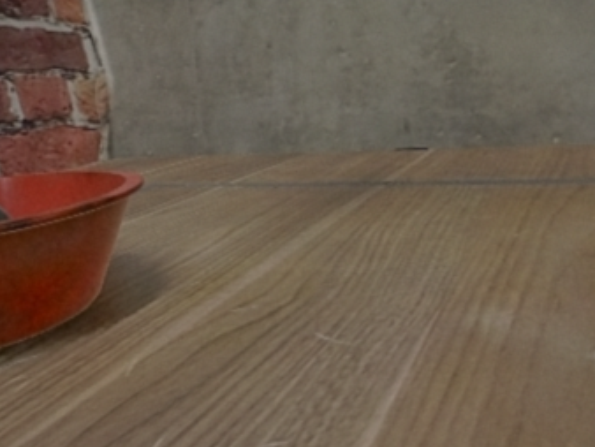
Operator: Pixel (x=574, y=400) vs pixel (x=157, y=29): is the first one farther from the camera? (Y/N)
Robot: N.
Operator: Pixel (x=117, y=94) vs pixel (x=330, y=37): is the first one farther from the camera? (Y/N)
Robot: Y.
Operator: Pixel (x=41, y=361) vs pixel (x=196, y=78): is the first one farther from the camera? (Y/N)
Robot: N.
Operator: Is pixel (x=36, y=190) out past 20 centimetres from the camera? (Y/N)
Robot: Y.
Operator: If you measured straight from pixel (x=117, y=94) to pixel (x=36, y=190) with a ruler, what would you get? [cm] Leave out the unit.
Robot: 63.3
